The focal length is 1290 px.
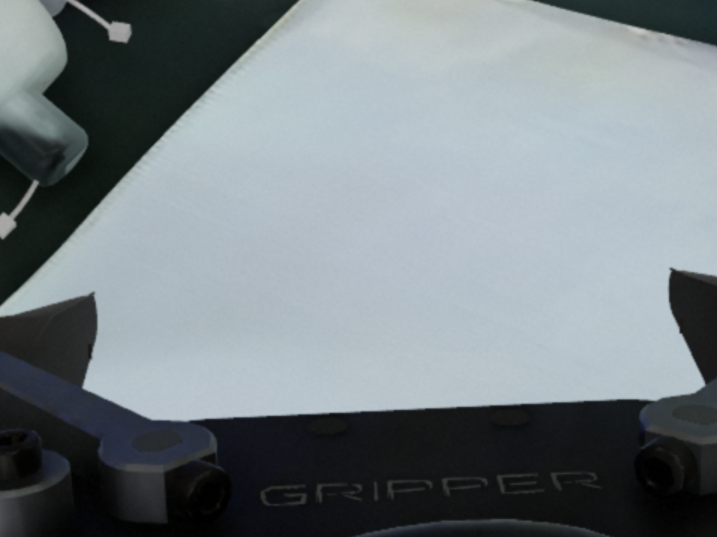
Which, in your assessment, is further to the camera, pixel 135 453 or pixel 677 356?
pixel 677 356

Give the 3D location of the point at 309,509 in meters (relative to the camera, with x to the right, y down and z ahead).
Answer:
(-0.005, 0.023, 0.123)

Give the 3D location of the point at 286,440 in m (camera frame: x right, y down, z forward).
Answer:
(-0.008, 0.018, 0.138)

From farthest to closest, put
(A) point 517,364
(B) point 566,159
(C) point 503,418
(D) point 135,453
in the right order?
(B) point 566,159
(A) point 517,364
(C) point 503,418
(D) point 135,453

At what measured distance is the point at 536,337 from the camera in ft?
1.363

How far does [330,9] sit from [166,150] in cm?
8.3

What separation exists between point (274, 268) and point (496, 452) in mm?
296

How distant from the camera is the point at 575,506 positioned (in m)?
0.121

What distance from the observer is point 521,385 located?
408mm

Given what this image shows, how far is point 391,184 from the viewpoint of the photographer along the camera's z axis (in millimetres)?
440

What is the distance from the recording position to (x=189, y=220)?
0.434 metres

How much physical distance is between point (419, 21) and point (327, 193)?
0.263 feet

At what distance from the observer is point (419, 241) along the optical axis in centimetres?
43.1

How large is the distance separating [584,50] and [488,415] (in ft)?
1.128

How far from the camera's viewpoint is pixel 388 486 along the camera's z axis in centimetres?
12.7

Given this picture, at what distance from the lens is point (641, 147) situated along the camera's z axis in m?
0.447

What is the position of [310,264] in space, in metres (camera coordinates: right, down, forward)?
(-0.016, -0.002, 0.427)

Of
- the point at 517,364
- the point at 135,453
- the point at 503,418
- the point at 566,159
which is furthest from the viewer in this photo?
the point at 566,159

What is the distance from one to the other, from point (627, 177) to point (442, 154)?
0.065 metres

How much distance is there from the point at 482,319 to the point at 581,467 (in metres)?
0.290

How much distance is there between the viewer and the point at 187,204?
43.7 cm

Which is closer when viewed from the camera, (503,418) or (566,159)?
(503,418)

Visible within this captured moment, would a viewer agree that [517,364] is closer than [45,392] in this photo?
No
